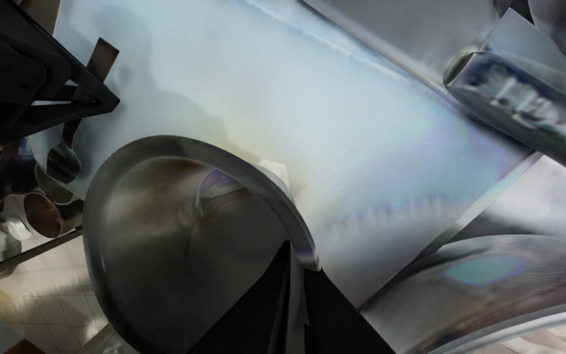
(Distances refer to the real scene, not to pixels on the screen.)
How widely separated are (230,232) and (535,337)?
224 millimetres

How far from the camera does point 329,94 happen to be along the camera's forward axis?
160mm

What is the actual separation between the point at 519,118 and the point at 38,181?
1097mm

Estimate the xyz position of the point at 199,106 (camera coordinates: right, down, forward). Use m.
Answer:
(-0.076, -0.064, 0.181)

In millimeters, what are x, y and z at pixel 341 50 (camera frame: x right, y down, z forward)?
(45, -96, 151)

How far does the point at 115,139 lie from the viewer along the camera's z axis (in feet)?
0.67

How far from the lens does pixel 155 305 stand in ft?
0.39

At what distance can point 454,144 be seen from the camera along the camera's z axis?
152 mm

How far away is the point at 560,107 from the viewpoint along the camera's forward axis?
0.12 meters

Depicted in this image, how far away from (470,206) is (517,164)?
1.65 inches

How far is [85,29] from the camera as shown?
0.18 meters

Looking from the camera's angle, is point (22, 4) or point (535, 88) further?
point (22, 4)

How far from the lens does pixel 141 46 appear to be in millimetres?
178

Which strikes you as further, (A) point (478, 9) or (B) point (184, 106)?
(B) point (184, 106)

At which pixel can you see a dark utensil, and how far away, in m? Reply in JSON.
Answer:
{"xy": [61, 171], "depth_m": 0.188}

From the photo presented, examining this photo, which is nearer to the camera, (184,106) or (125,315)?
(125,315)

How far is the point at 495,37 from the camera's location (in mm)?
134

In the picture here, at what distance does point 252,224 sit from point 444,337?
0.451ft
